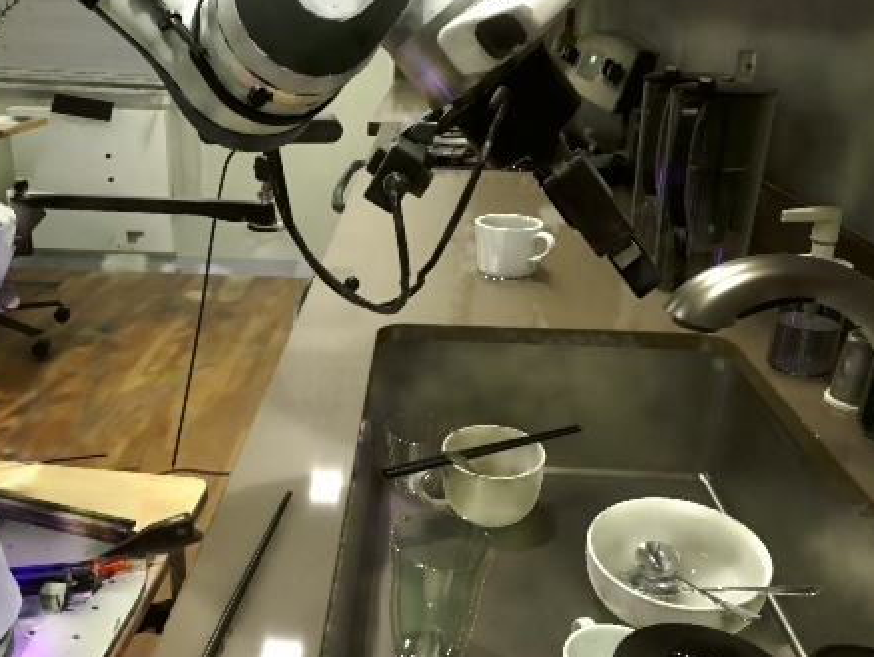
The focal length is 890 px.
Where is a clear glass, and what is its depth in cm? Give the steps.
Position in the image: (428, 624)
Endpoints: (391, 593), (482, 593)
Apparent span = 482 - 391 = 91 px
Actual span ≈ 7.5 cm
Depth = focal length * actual span / apparent span = 890 * 7.5 / 91 = 73.4 cm
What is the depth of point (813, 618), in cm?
77.7
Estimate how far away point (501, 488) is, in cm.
91.0
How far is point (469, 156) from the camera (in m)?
2.015
